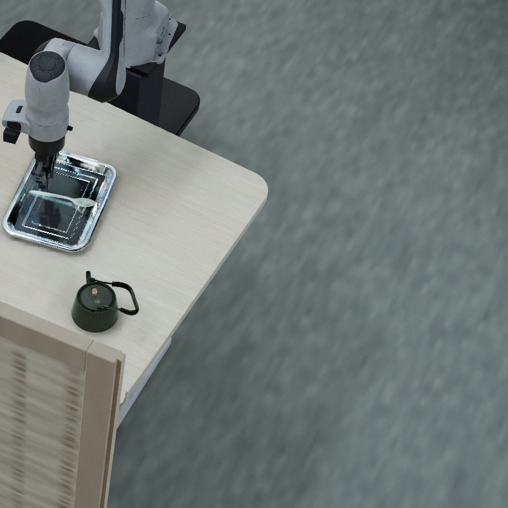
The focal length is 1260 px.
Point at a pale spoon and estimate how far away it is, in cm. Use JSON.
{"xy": [89, 203], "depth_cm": 274.1}
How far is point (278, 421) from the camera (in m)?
3.31
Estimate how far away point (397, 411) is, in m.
3.38
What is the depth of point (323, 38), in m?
4.25
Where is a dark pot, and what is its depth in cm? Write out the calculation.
Location: (107, 321)
Edge pixels: (97, 332), (115, 281)
Size in the image = √((115 − 97)² + (332 − 281)²) = 54 px
Actual size ≈ 10.9 cm
Distance from the camera = focal length × actual size ÷ size in the image = 1260 × 10.9 ÷ 54 = 254.3 cm
